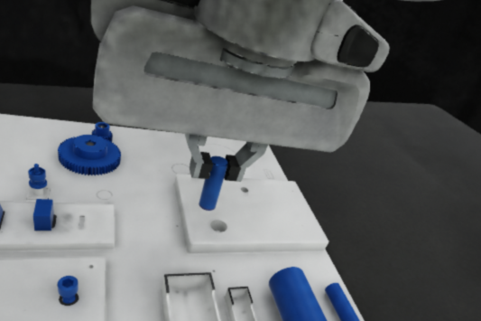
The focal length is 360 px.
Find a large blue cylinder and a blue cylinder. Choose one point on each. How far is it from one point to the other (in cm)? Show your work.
Large blue cylinder: at (304, 302), depth ≈ 29.0 cm
Blue cylinder: at (215, 184), depth ≈ 31.7 cm
Offset across the image ≈ 12.1 cm
Depth offset = 31.7 − 29.0 = 2.7 cm
Straight-line distance = √(offset across the image² + depth offset²) = √(12.1² + 2.7²) = 12.4 cm
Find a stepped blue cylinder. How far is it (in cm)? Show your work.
Location: (40, 176)
Opposite edges: (36, 163), (38, 188)
Span in pixels = √((38 − 36)² + (188 − 163)²) = 25 px
True span ≈ 2.3 cm
Distance = focal length × true span / span in pixels = 360 × 2.3 / 25 = 33.1 cm
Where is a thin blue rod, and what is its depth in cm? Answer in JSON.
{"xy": [353, 320], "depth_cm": 31.5}
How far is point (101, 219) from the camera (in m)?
0.328
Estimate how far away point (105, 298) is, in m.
0.271
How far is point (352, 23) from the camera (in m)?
0.225
